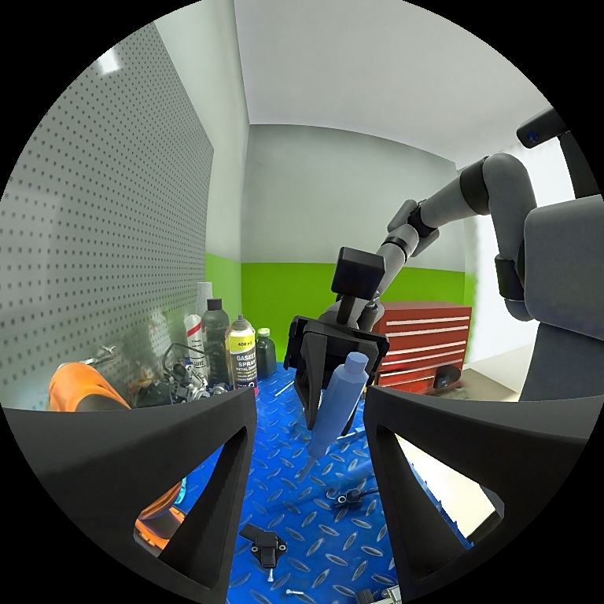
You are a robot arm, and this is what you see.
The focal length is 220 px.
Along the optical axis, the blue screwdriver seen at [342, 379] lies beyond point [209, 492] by 7.7 centimeters.
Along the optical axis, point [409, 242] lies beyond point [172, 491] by 33.7 centimeters.
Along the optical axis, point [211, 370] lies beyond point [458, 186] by 25.1 centimeters.
